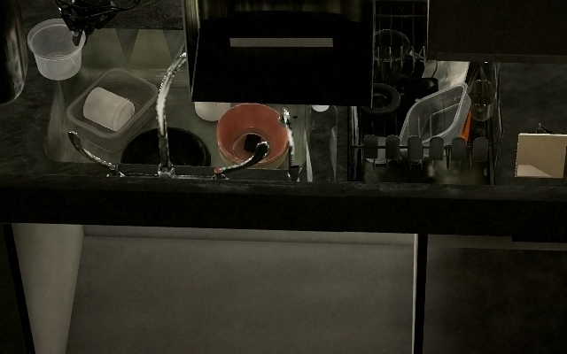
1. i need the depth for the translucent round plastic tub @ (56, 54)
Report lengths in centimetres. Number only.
430
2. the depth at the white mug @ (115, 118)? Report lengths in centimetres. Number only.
436
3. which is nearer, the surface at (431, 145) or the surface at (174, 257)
surface at (431, 145)
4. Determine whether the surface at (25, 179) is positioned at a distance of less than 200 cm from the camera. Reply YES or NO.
NO
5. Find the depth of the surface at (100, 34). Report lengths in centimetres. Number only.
443
